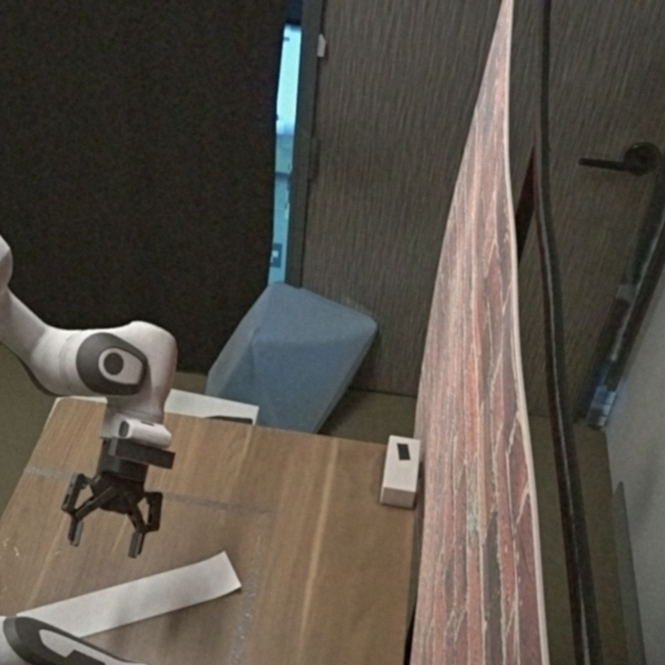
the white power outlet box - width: 0.2 ft
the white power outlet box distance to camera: 6.0 ft
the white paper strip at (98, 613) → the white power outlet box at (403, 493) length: 1.9 ft
